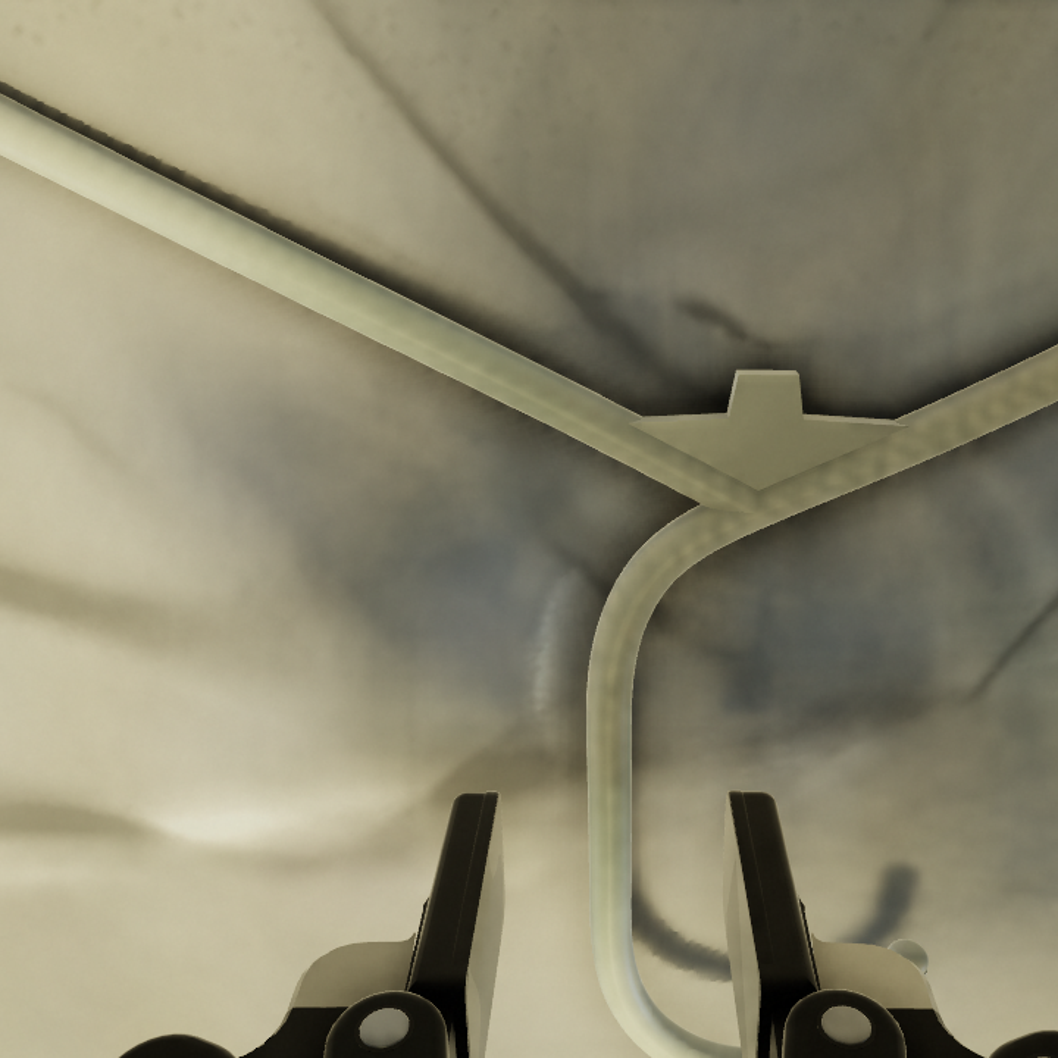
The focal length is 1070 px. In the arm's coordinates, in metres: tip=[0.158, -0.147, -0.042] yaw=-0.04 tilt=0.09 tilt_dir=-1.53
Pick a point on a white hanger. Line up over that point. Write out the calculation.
White hanger: pixel (695, 454)
Spot straight below the gripper: (615, 796)
Error right in the picture ≈ 0.011 m
Error up in the picture ≈ 0.053 m
Picture right, in the arm's axes = (cos(yaw), sin(yaw)) = (cos(-0.04), sin(-0.04)) = (0.999, -0.040)
Picture up, in the arm's axes = (-sin(yaw), cos(yaw)) = (0.040, 0.999)
Move = error right · picture right + error up · picture up = 0.011 · (0.999, -0.040) + 0.053 · (0.040, 0.999) = (0.013, 0.053) m
Goal = tip + move = (0.158, -0.147) + (0.013, 0.053) = (0.171, -0.094) m
Length of the move = √(0.013² + 0.053²) = 0.055 m
Lined up already (within 0.02 m)? 0.055 ≥ 0.02, so no
